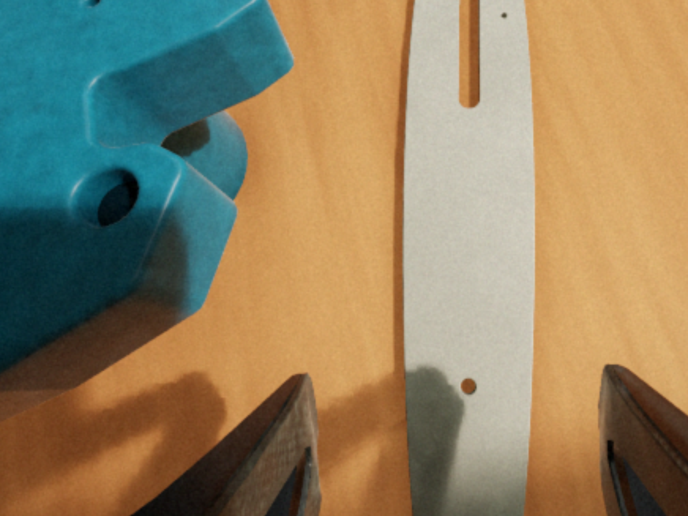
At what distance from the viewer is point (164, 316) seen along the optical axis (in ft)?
0.262

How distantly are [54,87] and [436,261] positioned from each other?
0.310 ft

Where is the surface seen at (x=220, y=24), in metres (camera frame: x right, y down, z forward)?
(-0.017, -0.036, 0.074)

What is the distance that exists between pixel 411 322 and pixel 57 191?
9.0 cm

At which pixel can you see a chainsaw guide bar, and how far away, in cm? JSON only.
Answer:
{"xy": [482, 299], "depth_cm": 13.3}

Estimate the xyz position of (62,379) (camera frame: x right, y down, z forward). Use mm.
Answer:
(-35, 15, 81)

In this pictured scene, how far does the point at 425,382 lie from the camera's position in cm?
13.4

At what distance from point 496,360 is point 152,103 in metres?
0.100

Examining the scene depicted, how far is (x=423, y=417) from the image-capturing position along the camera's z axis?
133 millimetres

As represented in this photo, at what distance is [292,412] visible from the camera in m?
0.086

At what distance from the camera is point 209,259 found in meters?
0.083

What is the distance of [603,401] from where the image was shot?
0.088 m

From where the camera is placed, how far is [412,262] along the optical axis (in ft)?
0.454

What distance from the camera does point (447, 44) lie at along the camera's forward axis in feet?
0.472
